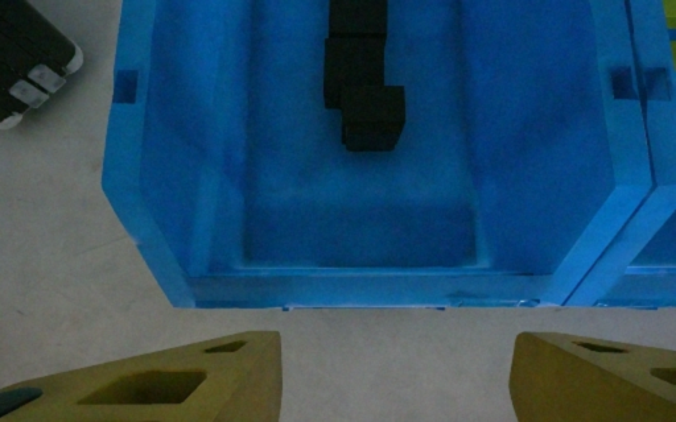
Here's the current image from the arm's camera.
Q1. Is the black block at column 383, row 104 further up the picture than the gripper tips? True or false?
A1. True.

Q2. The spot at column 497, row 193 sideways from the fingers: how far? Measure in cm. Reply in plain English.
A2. 6.4 cm right.

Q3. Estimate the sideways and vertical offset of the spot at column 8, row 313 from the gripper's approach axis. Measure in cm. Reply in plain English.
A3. To line the gripper up with the spot at column 8, row 313 in its own frame, it should move 18.6 cm left and 6.9 cm down.

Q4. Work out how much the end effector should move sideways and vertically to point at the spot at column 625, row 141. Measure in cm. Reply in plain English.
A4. Needs 6.9 cm right and 3.2 cm up to point at the spot at column 625, row 141.

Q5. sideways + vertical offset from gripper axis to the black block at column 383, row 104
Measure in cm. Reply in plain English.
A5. In the end effector's frame, pointing the fingers straight at the black block at column 383, row 104 calls for a shift of 1.2 cm right and 3.7 cm up.

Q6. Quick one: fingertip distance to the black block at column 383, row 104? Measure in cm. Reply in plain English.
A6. My estimate: 14.9 cm.

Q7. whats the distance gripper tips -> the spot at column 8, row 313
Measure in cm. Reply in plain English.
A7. My estimate: 23.4 cm.

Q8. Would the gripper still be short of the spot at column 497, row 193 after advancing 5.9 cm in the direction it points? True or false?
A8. True.

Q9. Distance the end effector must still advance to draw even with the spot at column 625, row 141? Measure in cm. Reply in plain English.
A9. Still 5.1 cm.

